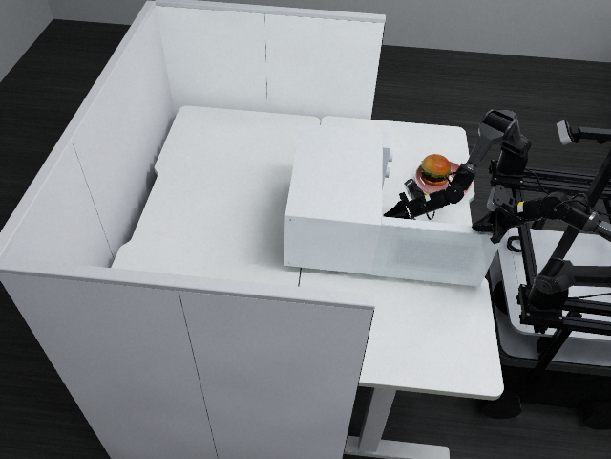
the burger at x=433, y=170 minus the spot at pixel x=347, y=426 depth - 37 cm
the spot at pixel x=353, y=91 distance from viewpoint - 226 cm
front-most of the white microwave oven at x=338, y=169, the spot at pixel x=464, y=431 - the white microwave oven at x=338, y=169
